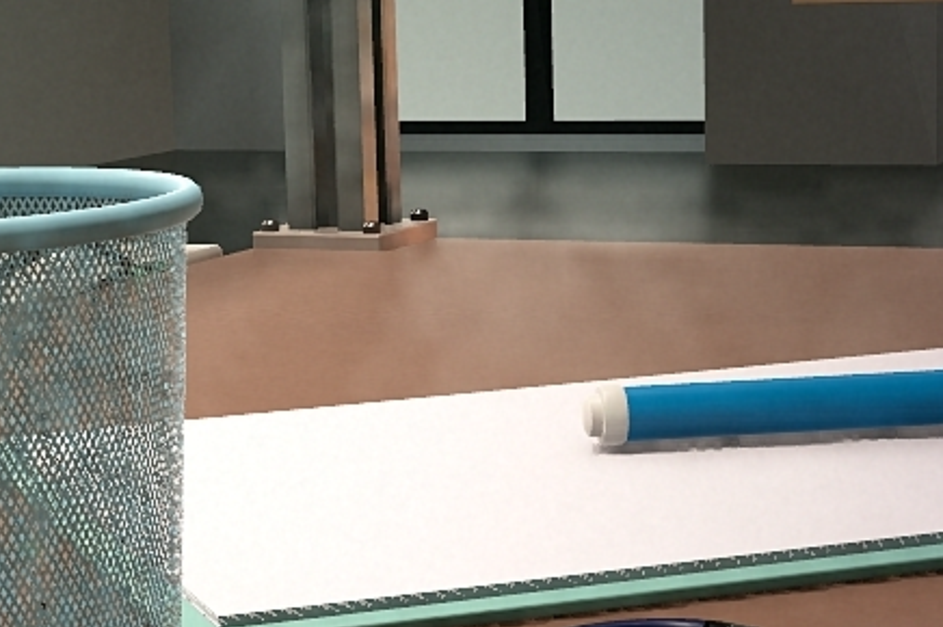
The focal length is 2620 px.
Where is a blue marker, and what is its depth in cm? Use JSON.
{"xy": [688, 405], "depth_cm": 66.2}
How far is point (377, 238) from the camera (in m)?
1.152
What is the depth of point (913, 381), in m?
0.666
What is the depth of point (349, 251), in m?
1.149
